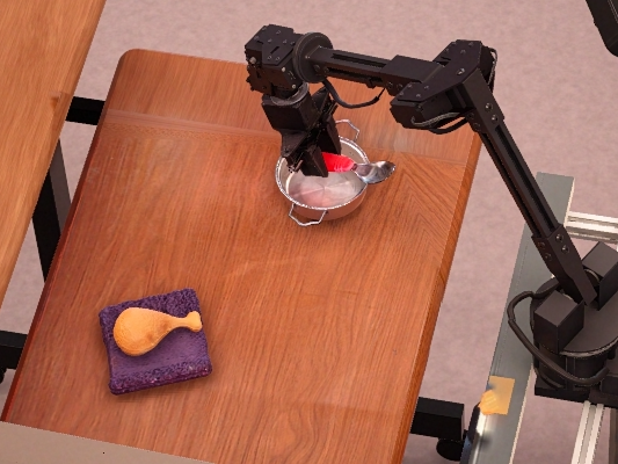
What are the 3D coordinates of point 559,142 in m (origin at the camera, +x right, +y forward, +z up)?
(0.334, 3.991, 0.120)

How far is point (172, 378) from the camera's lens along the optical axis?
3.008m

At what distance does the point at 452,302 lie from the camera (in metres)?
3.841

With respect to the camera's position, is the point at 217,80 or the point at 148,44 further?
the point at 148,44

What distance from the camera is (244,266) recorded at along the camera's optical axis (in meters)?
3.106

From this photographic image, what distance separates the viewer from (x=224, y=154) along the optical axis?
10.487 feet

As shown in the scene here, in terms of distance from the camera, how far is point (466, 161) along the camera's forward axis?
317.7 centimetres

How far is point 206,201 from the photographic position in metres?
3.160

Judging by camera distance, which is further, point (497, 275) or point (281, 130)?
point (497, 275)

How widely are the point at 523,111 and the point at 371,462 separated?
3.811 feet

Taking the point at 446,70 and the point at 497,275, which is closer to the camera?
the point at 446,70

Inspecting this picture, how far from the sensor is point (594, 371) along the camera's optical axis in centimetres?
294.7

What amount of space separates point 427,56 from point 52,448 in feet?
4.930

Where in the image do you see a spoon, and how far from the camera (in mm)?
(370, 175), 3098 mm

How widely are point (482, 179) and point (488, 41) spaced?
0.789 ft

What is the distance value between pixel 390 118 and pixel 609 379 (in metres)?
0.440

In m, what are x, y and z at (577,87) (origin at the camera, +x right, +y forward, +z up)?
(0.364, 4.047, 0.195)

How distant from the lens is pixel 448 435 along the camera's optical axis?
3.652 metres
